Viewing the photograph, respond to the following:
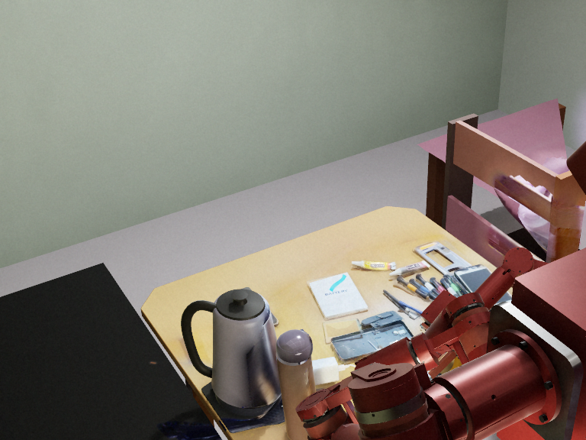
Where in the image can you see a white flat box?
(339, 287)

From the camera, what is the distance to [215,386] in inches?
66.28

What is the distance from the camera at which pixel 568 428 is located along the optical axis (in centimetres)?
110.1

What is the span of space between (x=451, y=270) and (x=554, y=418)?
0.953 metres

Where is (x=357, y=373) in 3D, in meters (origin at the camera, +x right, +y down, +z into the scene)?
(0.082, 0.194, 1.091)

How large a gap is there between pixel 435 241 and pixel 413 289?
21.1 centimetres

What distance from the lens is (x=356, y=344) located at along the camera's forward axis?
1.840 meters

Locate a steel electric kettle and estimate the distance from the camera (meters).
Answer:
(233, 365), 1.624 meters

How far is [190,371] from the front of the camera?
1.796 m

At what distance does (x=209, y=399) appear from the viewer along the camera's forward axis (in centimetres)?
171.9

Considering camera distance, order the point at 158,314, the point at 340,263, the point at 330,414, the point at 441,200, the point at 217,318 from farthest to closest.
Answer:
the point at 441,200 → the point at 340,263 → the point at 158,314 → the point at 217,318 → the point at 330,414

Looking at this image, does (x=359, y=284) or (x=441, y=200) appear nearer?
(x=359, y=284)

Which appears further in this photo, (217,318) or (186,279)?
(186,279)

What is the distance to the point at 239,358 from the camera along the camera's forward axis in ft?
5.288

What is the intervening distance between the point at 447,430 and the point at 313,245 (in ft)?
3.760

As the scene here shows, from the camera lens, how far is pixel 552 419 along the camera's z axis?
3.649ft

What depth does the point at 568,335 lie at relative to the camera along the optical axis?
43.18 inches

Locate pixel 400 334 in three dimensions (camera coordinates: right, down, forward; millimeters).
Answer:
(233, 246, 1860)

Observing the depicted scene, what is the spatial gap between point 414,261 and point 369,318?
0.252 meters
